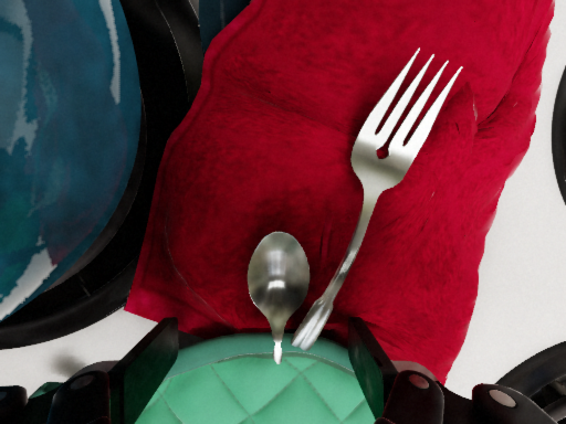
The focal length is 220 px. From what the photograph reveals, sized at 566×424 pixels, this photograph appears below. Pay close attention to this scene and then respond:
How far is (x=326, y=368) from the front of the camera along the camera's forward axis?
0.110 metres

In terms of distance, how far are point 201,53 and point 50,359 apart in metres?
0.184

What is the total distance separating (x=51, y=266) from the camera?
0.224ft

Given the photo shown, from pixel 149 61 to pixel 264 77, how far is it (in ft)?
0.262

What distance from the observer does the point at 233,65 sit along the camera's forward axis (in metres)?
0.092

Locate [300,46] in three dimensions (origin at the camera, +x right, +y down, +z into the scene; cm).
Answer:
(0.7, -7.1, 9.3)

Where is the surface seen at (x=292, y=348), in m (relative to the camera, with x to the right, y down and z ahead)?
(0.005, 0.068, 0.109)

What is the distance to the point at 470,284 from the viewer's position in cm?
10.9

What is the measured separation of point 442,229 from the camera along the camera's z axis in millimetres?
103

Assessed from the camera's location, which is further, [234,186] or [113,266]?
[113,266]

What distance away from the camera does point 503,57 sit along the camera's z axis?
90 mm

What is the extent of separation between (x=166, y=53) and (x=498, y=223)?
0.217 metres

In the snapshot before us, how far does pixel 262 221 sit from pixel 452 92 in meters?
0.099

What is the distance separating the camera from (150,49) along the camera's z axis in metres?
0.123

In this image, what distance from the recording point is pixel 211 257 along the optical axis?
0.339ft

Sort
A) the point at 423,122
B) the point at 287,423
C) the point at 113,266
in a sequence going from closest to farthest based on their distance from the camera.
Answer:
the point at 423,122 < the point at 287,423 < the point at 113,266

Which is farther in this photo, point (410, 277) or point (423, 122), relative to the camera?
point (410, 277)
